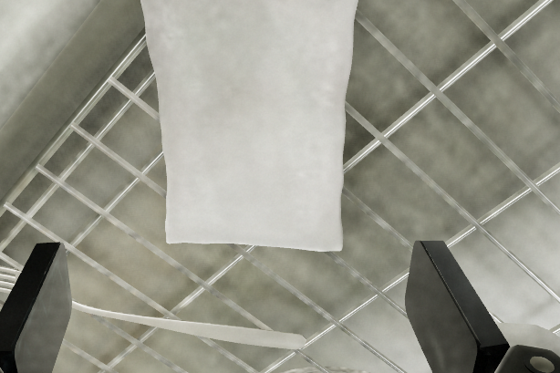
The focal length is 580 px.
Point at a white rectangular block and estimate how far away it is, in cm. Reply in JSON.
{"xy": [264, 154], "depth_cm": 21.3}
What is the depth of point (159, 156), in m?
0.243
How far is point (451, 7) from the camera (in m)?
0.228
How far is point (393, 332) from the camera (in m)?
0.315
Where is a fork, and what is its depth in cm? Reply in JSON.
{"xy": [243, 334], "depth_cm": 27.9}
